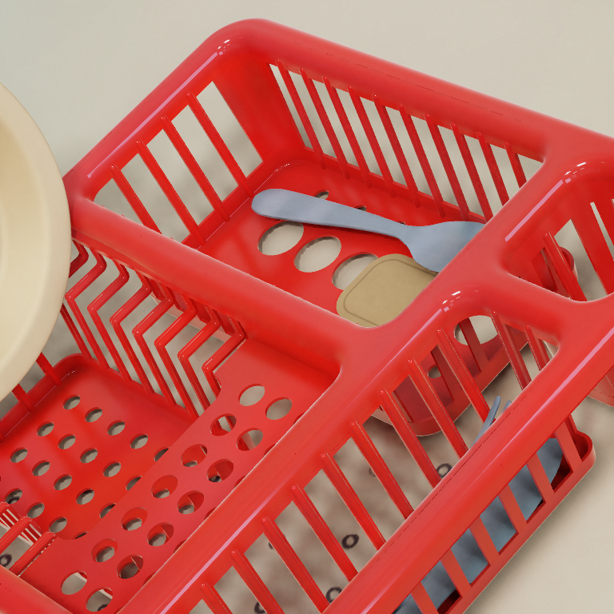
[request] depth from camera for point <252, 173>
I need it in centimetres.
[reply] Looks like 105.1 centimeters.
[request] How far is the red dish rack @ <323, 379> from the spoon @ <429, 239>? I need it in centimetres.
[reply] Straight line: 11.9 centimeters.
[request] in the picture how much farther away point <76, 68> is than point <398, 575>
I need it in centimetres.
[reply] It's 41.0 centimeters deeper.
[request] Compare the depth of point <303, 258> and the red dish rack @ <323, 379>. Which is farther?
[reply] Point <303, 258> is the farther one.
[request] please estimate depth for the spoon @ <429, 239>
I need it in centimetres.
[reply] It's roughly 97.9 centimeters from the lens.
